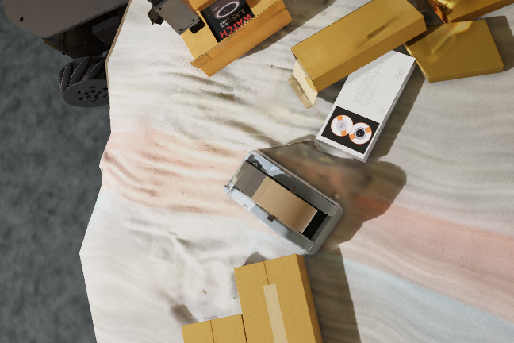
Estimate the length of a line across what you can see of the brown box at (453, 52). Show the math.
Actual size ≈ 9.8 cm
Opposite edges: (449, 23), (457, 78)
Size in pixels = √((457 - 449)² + (78 - 23)²) = 56 px
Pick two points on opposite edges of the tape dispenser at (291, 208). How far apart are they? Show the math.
Actual size ≈ 9.1 cm
Opposite edges: (264, 191), (310, 221)
Size in pixels = √((310 - 264)² + (221 - 191)²) = 55 px
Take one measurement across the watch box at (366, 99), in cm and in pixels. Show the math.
Actual size ≈ 9.7 cm
Opposite edges: (342, 87), (391, 112)
Size in pixels = √((391 - 342)² + (112 - 87)²) = 55 px
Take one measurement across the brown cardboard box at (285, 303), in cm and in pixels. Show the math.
Actual size ≈ 12.4 cm
Opposite edges: (242, 313), (312, 297)
Size in pixels = √((312 - 242)² + (313 - 297)²) = 72 px
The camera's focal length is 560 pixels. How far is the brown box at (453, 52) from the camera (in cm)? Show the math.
Depth = focal length · actual size / size in pixels = 560 · 9.8 / 56 = 98.0 cm
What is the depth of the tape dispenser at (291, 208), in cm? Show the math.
Depth = focal length · actual size / size in pixels = 560 · 9.1 / 55 = 92.7 cm
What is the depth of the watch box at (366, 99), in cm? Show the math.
Depth = focal length · actual size / size in pixels = 560 · 9.7 / 55 = 98.8 cm
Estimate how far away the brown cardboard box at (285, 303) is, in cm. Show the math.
Depth = focal length · actual size / size in pixels = 560 · 12.4 / 72 = 96.4 cm
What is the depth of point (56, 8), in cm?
151.8
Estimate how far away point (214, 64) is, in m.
1.116
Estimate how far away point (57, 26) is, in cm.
150.4
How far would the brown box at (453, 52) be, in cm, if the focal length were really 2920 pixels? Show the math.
Depth = focal length · actual size / size in pixels = 2920 · 9.8 / 56 = 511.0 cm
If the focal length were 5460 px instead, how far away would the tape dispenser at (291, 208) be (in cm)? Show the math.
Depth = focal length · actual size / size in pixels = 5460 · 9.1 / 55 = 903.4 cm
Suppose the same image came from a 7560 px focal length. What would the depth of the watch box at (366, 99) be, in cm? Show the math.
Depth = focal length · actual size / size in pixels = 7560 · 9.7 / 55 = 1333.3 cm
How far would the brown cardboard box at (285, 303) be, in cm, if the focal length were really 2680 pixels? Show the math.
Depth = focal length · actual size / size in pixels = 2680 · 12.4 / 72 = 461.6 cm
